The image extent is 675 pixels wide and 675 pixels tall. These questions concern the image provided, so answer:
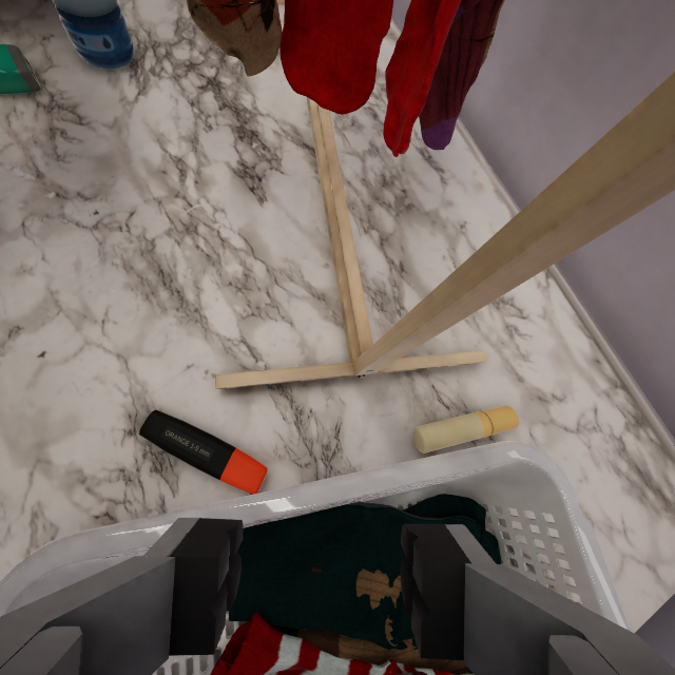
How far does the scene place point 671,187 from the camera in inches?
3.11

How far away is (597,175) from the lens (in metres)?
0.08

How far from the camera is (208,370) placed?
11.83 inches

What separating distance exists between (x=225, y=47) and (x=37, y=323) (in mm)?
278

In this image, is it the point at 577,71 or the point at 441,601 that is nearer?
the point at 441,601

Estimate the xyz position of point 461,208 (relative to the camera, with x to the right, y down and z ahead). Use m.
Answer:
(0.169, -0.176, 0.429)

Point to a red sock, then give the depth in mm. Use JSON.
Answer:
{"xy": [412, 81], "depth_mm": 246}

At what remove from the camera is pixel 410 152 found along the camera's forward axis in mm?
444

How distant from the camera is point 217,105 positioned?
403mm

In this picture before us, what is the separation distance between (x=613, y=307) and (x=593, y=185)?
0.42m

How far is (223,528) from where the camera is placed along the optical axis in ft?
0.23

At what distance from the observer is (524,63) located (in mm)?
384

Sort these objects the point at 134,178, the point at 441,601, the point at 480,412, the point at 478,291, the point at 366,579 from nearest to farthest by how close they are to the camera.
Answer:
the point at 441,601, the point at 478,291, the point at 366,579, the point at 480,412, the point at 134,178

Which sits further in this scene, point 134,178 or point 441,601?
point 134,178

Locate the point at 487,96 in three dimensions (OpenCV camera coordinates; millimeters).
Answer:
(209, -335, 438)

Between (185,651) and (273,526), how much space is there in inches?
7.65

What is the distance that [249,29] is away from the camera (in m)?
0.22

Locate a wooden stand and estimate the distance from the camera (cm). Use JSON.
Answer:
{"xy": [526, 248], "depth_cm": 10.0}

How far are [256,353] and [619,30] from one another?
470mm
